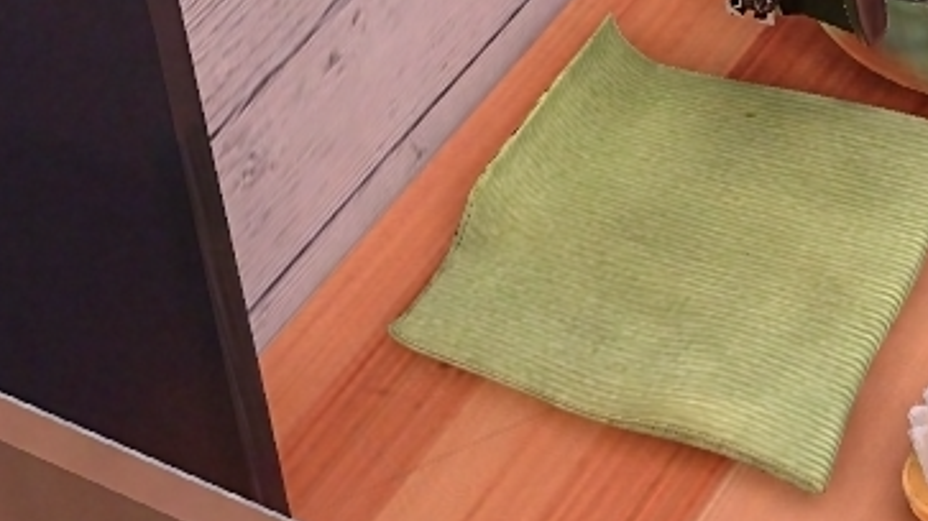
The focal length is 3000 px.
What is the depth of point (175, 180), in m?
0.529
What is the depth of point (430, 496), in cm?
62.5
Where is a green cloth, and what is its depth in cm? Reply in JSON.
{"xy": [742, 348], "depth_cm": 64.4}
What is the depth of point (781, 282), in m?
0.658
